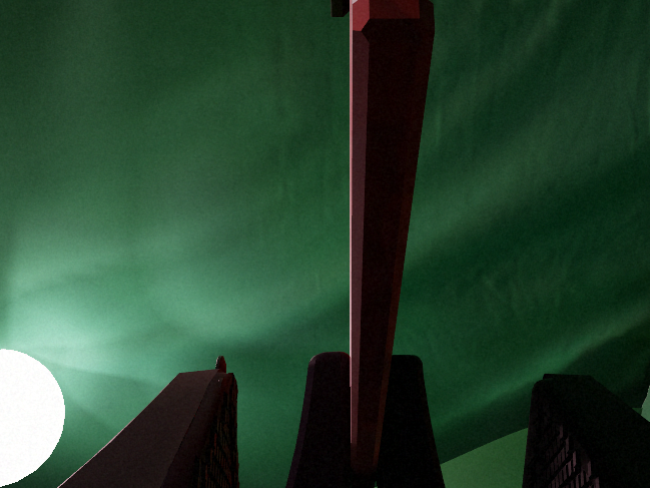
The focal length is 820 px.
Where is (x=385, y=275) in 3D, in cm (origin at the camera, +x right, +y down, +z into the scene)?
(0.5, 0.2, 6.2)

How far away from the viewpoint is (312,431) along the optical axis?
125 millimetres

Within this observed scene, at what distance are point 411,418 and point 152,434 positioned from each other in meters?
0.06

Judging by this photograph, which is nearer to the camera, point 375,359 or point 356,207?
point 356,207

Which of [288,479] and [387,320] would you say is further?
[288,479]

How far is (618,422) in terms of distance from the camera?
2.75 inches

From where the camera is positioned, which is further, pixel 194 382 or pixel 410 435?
pixel 410 435

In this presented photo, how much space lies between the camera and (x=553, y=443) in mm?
75

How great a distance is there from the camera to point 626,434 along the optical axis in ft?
0.22

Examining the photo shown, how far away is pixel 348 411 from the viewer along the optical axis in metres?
0.13

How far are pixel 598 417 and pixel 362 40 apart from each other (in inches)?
1.79

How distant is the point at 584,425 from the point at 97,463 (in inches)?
1.57

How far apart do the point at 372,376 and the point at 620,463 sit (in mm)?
28

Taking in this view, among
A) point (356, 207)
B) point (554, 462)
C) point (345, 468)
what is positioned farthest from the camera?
point (345, 468)

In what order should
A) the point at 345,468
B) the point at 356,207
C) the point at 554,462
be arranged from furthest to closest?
the point at 345,468
the point at 554,462
the point at 356,207

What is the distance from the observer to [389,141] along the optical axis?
0.153ft

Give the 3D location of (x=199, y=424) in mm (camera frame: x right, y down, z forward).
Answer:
(-11, 15, 70)

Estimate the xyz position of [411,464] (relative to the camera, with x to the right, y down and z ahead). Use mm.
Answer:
(13, 33, 121)

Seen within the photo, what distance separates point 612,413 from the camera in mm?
72

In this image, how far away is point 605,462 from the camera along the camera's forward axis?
0.06m

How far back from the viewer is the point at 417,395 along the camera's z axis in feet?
0.41

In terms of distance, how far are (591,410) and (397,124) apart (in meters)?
0.04
